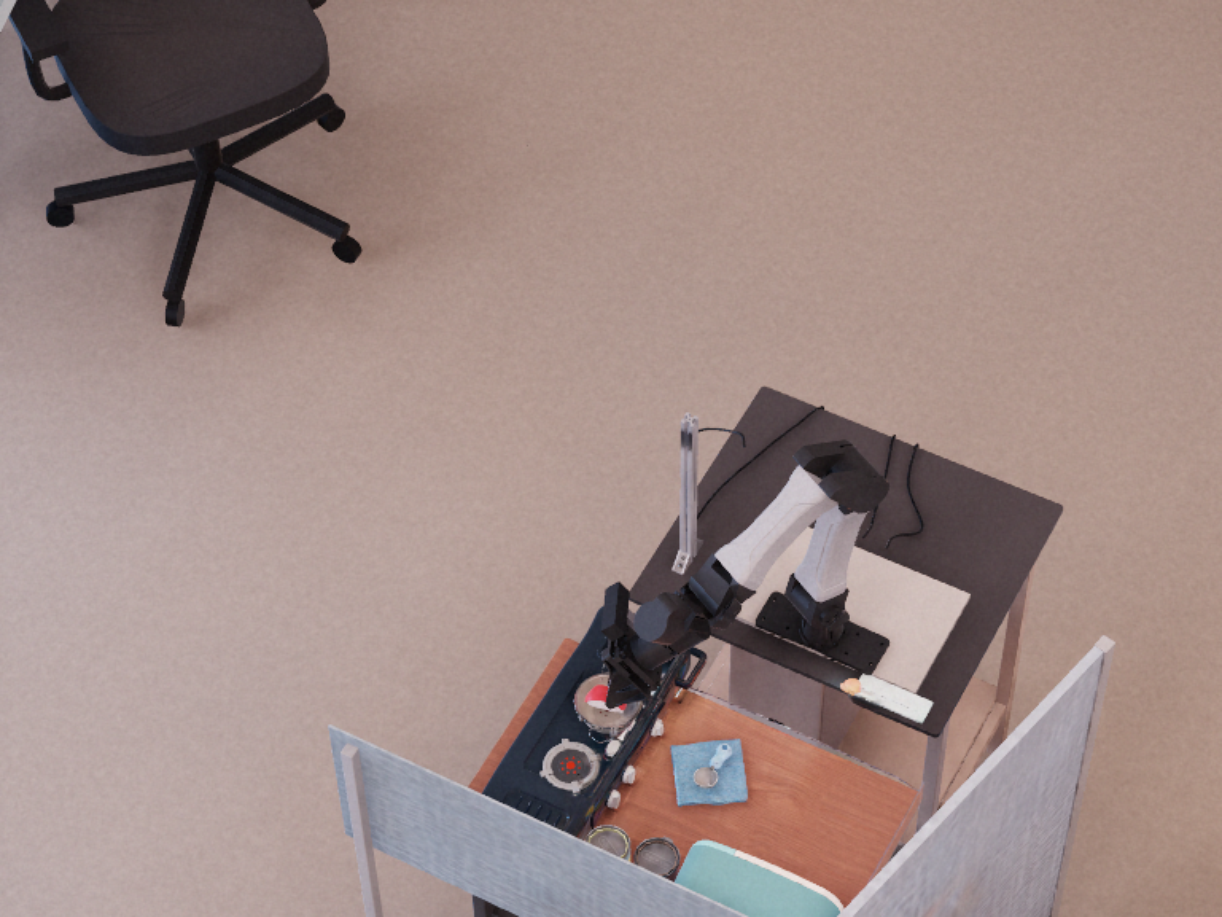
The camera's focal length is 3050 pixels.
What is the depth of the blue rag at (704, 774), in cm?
446.8
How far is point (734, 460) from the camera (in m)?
4.852
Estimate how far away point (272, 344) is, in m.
5.938
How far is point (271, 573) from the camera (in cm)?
560.4
